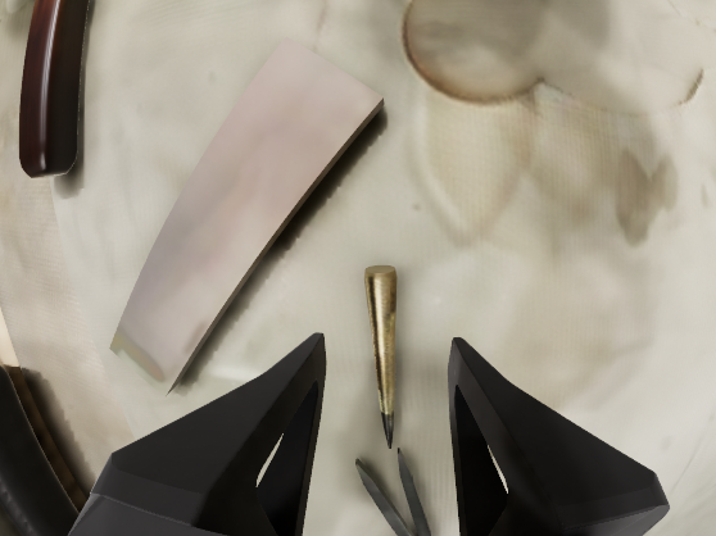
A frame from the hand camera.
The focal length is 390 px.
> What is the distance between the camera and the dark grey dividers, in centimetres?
23.5 centimeters
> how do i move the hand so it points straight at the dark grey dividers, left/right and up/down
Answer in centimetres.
1.4 centimeters left / 17.1 centimeters down
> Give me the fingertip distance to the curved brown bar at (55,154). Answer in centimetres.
23.5 centimeters
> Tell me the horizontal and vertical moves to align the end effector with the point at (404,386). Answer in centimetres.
0.7 centimeters right / 9.7 centimeters down
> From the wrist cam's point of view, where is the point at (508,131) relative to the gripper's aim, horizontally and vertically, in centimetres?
6.3 centimeters right / 4.8 centimeters up
